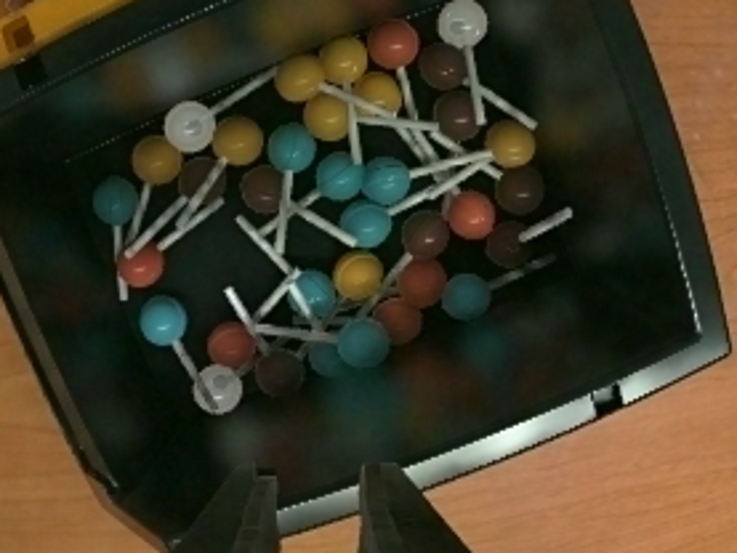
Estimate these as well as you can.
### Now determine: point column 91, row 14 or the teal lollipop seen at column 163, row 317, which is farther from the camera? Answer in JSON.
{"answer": "teal lollipop seen at column 163, row 317"}

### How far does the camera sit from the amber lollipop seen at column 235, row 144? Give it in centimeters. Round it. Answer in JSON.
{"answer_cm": 18}

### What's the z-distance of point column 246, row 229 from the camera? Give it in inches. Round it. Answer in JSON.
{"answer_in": 8}

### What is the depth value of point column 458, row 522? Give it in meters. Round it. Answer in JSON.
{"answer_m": 0.23}

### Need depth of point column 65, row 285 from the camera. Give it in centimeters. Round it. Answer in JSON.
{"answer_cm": 17}

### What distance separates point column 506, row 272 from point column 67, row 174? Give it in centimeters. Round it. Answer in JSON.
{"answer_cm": 15}

